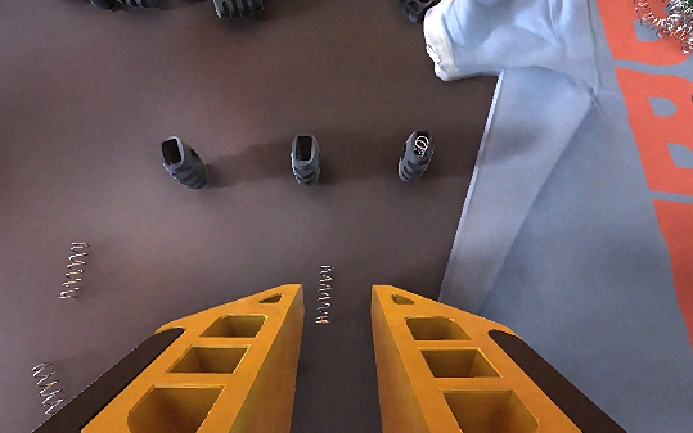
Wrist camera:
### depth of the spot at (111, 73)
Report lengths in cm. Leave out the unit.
12.9

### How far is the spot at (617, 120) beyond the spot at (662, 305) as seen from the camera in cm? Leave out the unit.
2.1

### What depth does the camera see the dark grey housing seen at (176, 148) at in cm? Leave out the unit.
10.3

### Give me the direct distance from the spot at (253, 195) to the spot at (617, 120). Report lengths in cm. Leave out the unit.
15.5

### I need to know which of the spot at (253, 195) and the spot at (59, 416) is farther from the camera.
spot at (253, 195)

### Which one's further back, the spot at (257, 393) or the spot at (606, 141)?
spot at (606, 141)

